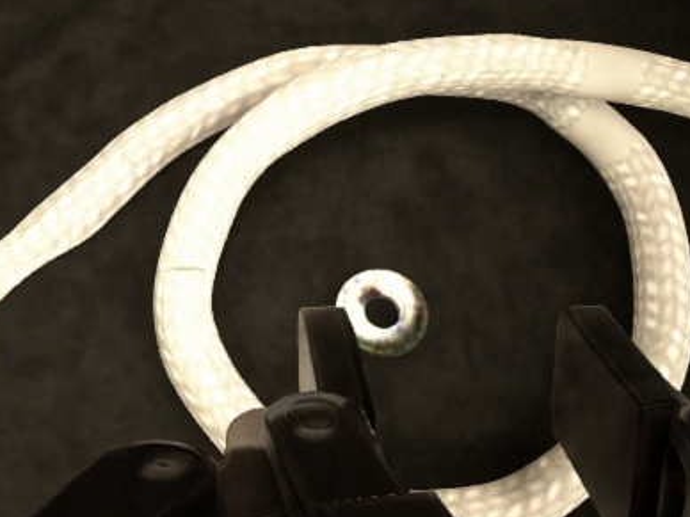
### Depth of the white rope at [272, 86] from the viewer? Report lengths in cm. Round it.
Approximately 26 cm.

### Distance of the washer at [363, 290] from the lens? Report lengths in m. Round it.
Roughly 0.25 m from the viewpoint.

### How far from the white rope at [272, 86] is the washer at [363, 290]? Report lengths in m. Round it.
About 0.06 m, straight-line.

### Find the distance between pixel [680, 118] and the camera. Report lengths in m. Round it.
0.29 m or so.

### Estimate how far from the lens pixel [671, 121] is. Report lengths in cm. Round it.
Close to 29 cm.

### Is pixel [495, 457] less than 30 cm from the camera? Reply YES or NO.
YES

